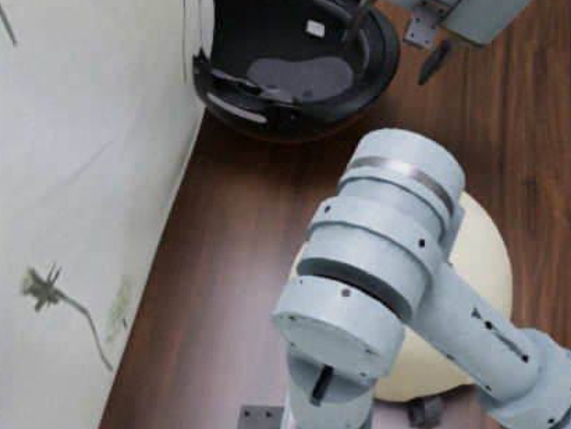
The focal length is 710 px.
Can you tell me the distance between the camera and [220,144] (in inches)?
34.77

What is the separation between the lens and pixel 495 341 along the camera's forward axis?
310 millimetres

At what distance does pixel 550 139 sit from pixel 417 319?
64.1 centimetres

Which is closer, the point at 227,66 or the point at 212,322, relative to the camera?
the point at 212,322

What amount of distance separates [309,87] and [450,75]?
192 mm

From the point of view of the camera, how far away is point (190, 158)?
0.88 m

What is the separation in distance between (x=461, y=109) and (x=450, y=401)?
37.1 centimetres

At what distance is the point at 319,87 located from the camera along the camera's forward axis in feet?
2.88

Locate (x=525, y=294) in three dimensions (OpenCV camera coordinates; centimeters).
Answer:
(26.4, 8.9, 76.6)

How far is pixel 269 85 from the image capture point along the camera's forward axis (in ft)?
2.91

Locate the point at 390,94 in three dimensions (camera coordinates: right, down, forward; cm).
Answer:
(13.5, -15.6, 90.7)

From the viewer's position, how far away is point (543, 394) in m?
0.32

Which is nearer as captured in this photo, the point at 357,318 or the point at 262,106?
the point at 357,318

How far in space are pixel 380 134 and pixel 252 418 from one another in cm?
24.9

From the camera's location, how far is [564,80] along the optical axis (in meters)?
0.90

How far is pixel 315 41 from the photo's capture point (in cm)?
89.0

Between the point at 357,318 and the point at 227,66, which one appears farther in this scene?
the point at 227,66
